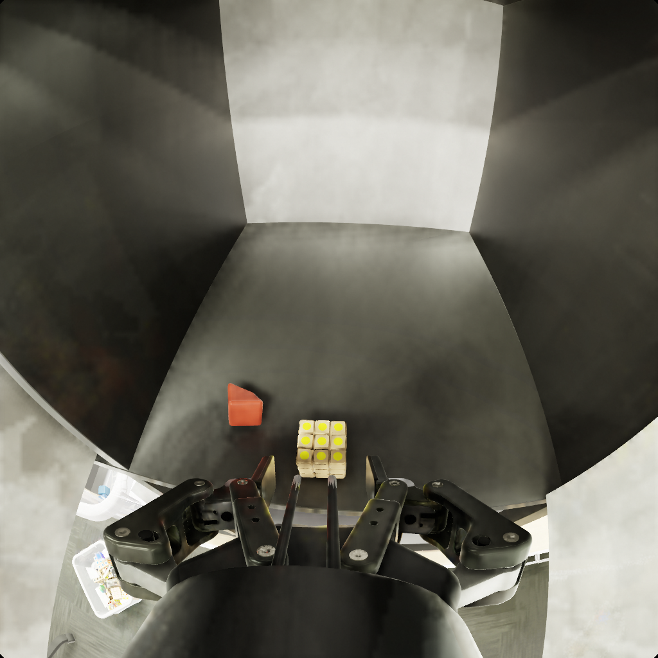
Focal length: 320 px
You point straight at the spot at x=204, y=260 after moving 13cm left and 16cm up.
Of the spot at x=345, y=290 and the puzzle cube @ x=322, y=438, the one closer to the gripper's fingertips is the puzzle cube @ x=322, y=438.
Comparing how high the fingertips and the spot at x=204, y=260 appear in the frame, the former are lower.
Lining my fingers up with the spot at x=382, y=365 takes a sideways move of 5cm right.
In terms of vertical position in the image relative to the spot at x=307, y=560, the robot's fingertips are further up.
